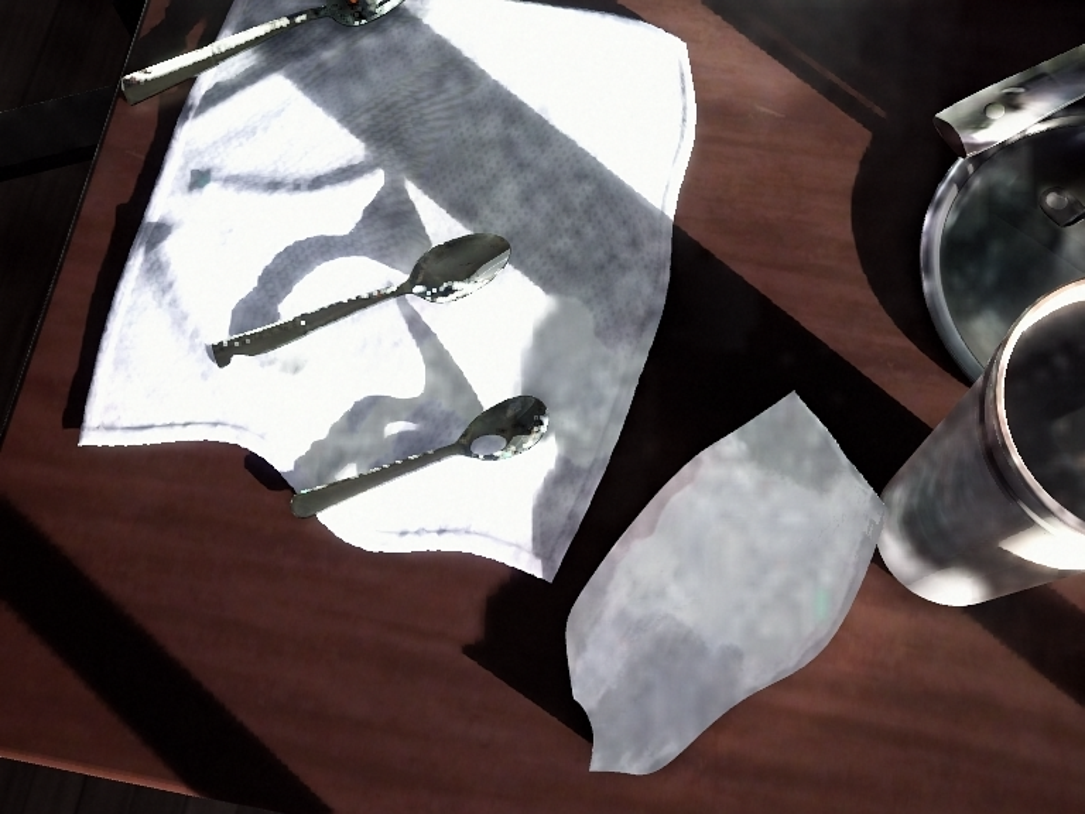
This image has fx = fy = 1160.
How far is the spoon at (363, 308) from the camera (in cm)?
59.1
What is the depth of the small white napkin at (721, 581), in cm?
54.2
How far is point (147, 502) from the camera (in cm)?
57.4
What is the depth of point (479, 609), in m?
0.554
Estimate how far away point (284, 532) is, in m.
0.568
